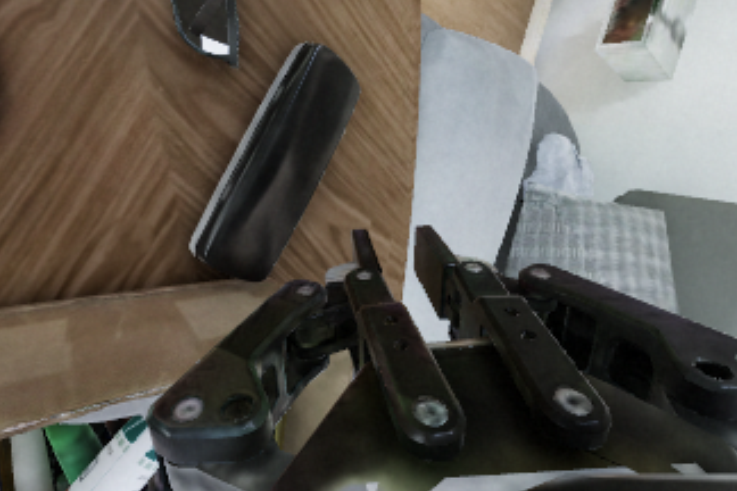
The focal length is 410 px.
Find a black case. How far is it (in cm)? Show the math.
Location: (249, 187)
Edge pixels: (224, 272), (334, 52)
Apparent span = √((334 − 224)² + (272 − 52)²) = 246 px
Physical span ≈ 15.6 cm
Depth = focal length × physical span ÷ apparent span = 410 × 15.6 ÷ 246 = 26.0 cm
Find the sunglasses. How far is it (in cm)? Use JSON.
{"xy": [205, 7], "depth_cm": 20.3}
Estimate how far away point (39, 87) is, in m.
0.202
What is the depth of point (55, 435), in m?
0.188
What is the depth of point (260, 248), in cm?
26.0
